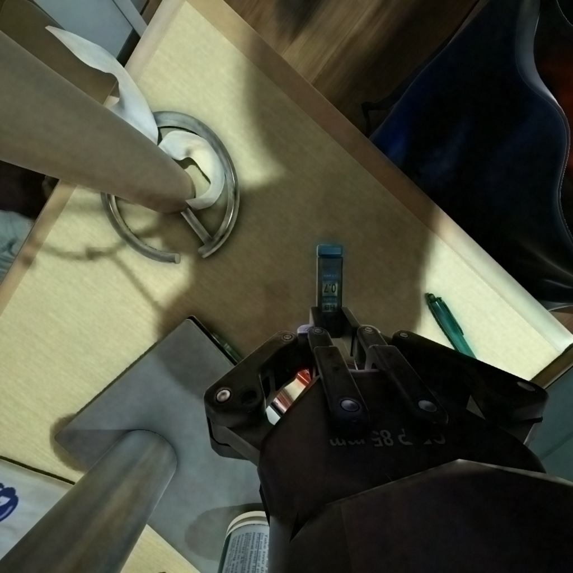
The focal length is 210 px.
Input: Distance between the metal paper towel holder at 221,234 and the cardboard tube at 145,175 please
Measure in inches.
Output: ~2.9 inches.
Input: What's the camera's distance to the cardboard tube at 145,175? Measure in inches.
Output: ~5.2 inches.
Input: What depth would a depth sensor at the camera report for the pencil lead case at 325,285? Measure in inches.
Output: ~6.3 inches.
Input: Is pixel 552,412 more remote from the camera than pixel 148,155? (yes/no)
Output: Yes.
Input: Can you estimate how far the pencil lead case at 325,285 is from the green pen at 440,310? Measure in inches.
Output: ~5.0 inches.
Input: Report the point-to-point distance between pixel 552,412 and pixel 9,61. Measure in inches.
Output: ~17.0 inches.
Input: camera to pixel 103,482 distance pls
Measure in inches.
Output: ~6.9 inches.
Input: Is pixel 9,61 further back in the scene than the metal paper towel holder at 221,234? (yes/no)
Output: No.
